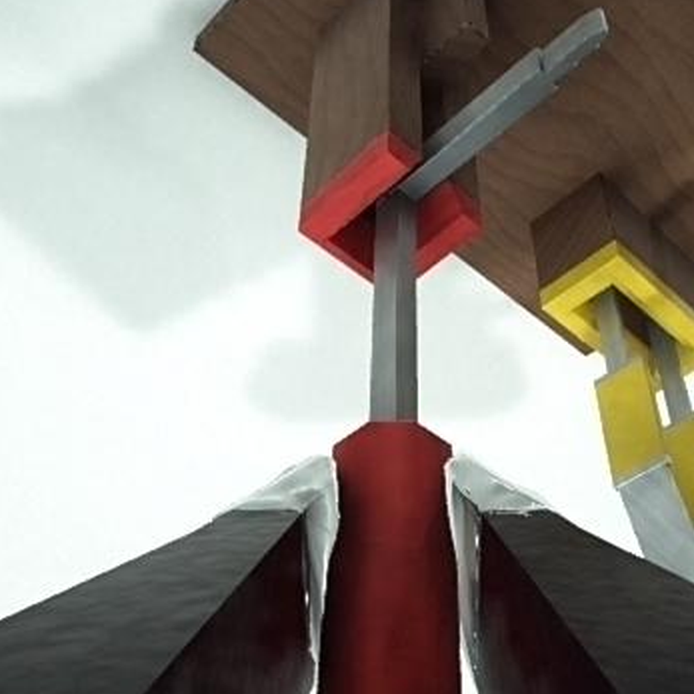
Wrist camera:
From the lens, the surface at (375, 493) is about 12.6 cm away.
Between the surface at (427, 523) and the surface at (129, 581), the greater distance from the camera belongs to the surface at (427, 523).
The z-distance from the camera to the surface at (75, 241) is 28.7 cm.
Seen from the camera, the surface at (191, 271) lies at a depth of 29.4 cm.
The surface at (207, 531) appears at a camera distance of 10.5 cm.
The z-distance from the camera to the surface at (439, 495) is 12.9 cm.
